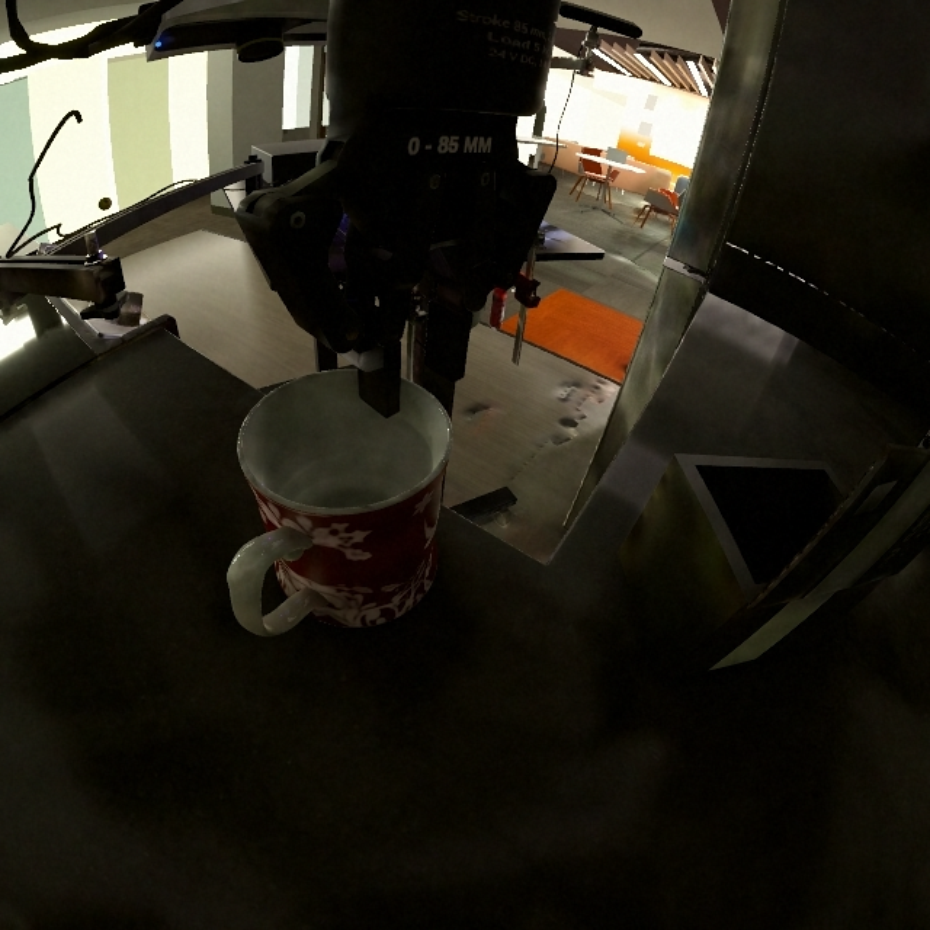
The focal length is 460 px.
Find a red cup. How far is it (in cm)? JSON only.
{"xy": [359, 557], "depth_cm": 18.0}
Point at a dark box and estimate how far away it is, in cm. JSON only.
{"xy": [715, 563], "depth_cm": 17.8}
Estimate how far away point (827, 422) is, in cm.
44.6
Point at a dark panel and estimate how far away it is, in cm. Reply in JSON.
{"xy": [756, 51], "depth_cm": 42.9}
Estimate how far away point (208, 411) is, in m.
0.323
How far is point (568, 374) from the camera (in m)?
2.085
